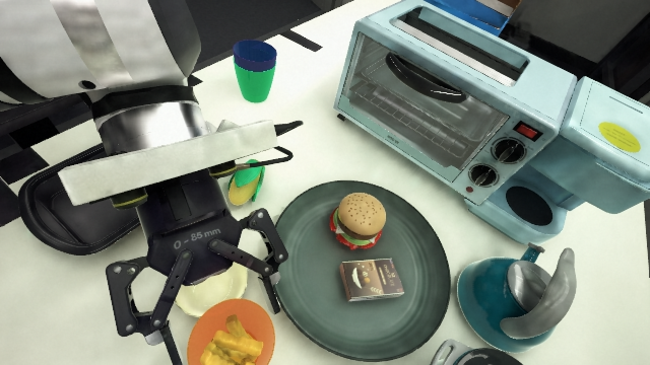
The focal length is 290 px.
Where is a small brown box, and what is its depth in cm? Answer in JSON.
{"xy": [367, 278], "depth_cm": 38.5}
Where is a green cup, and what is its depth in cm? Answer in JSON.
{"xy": [250, 83], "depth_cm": 53.9}
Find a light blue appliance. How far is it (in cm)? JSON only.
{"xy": [442, 65], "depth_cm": 40.6}
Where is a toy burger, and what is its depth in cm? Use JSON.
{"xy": [346, 223], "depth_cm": 39.1}
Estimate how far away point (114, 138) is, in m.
0.238
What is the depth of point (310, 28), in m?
0.813
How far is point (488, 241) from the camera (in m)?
0.492
